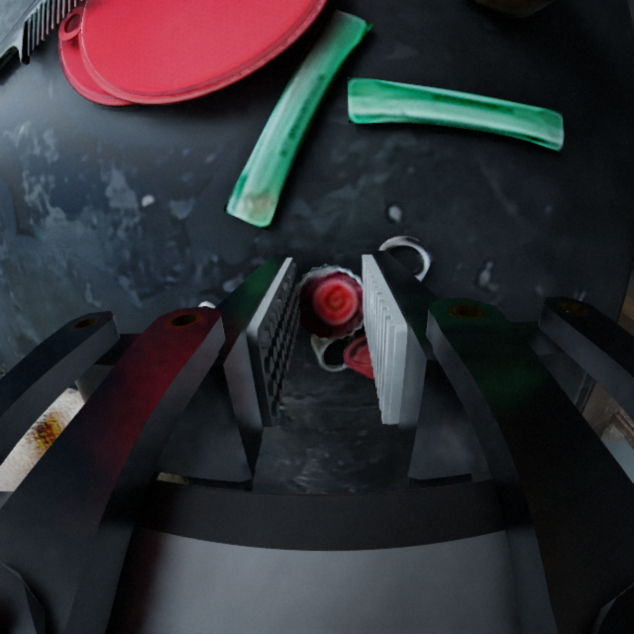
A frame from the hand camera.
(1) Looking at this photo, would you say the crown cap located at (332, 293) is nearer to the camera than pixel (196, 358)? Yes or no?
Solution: No.
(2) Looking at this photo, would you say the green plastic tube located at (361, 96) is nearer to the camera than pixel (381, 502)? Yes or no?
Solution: No.
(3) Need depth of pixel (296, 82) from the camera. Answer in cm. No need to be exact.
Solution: 8
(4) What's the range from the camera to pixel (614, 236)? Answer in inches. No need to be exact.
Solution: 4
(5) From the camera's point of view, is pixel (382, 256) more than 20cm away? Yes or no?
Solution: No.
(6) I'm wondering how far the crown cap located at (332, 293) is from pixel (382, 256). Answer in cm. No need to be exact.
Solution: 2
